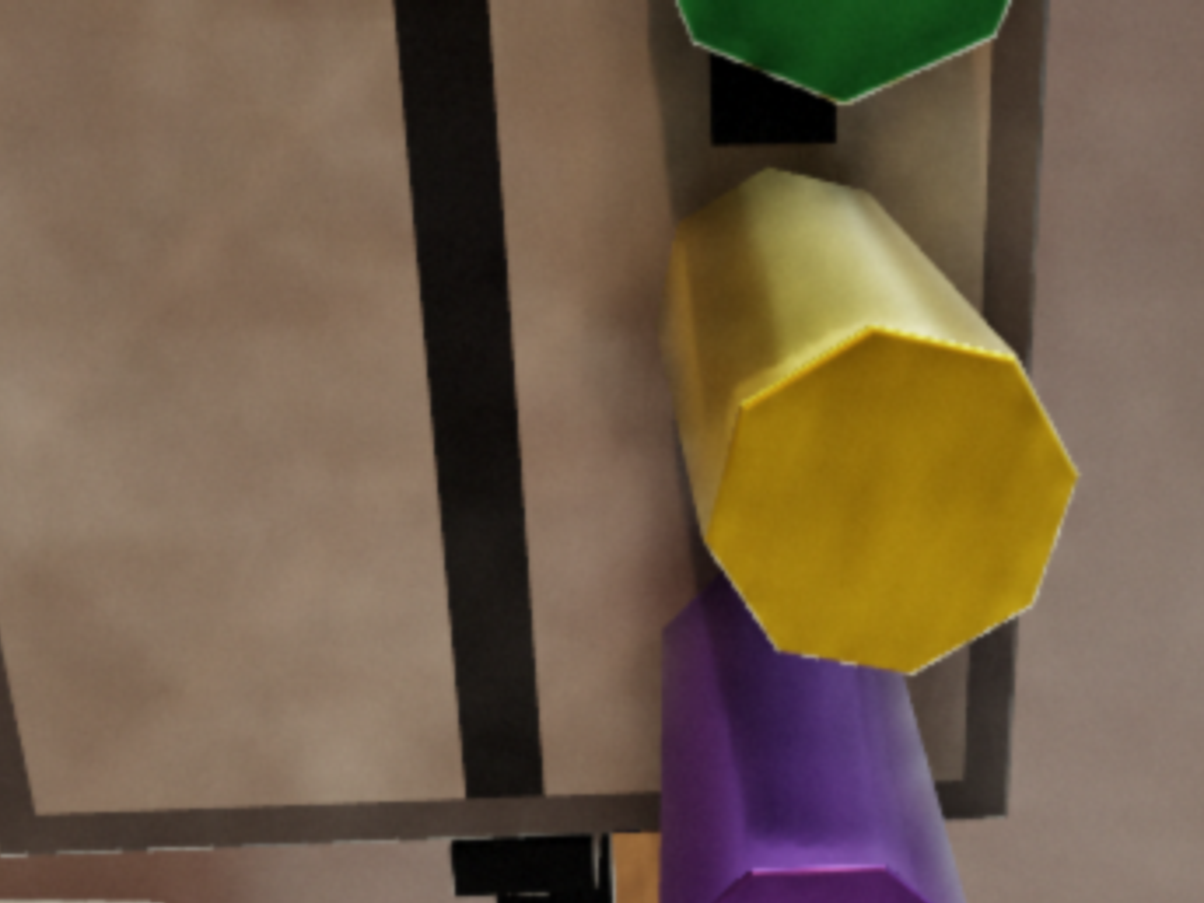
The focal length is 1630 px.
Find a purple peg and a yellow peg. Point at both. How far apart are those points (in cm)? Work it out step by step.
Purple peg: at (775, 848), depth ≈ 5.6 cm
Yellow peg: at (813, 484), depth ≈ 5.0 cm
Offset in the image plane ≈ 1.2 cm
Depth offset = 5.6 - 5.0 = 0.6 cm
Total distance = √(offset in the image plane² + depth offset²) = √(1.2² + 0.6²) = 1.3 cm
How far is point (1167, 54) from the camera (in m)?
0.438
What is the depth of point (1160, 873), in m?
0.522
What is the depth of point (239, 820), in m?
0.083
